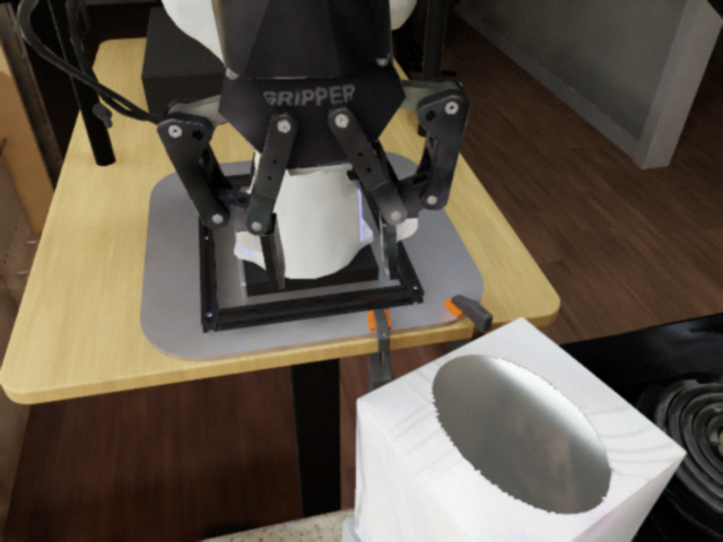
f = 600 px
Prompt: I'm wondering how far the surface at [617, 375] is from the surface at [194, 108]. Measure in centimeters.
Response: ~47.9 centimetres

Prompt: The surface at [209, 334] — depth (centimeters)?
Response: ~76.2 centimetres

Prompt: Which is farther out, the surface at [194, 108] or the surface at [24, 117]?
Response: The surface at [24, 117]

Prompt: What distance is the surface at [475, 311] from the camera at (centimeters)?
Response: ~76.5 centimetres

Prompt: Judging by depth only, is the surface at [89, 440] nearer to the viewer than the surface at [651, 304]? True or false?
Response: True

